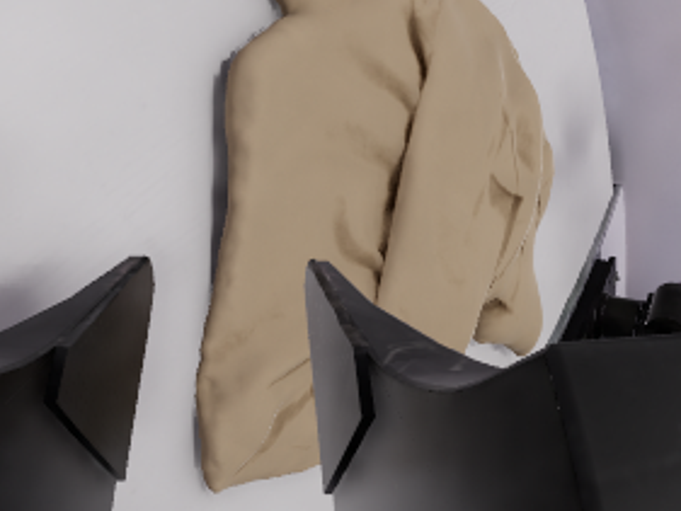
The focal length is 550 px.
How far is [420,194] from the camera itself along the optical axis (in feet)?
0.951

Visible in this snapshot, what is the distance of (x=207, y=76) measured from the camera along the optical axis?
229 millimetres

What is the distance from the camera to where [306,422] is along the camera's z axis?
0.282 meters

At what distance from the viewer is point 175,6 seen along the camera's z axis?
8.32 inches

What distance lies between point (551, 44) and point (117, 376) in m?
0.607

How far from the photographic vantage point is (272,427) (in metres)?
0.265

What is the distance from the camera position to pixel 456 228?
31.4 centimetres

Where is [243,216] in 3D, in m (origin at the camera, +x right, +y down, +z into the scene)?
(-0.041, -0.017, 0.229)

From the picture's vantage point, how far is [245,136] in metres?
0.223

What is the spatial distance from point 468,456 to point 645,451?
0.058 ft

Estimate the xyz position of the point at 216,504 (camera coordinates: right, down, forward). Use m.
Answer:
(-0.061, 0.132, 0.263)

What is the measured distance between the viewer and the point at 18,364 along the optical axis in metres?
0.062

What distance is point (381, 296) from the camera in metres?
0.288

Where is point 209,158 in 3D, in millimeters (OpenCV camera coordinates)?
(-58, -43, 235)

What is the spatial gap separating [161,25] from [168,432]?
182 millimetres
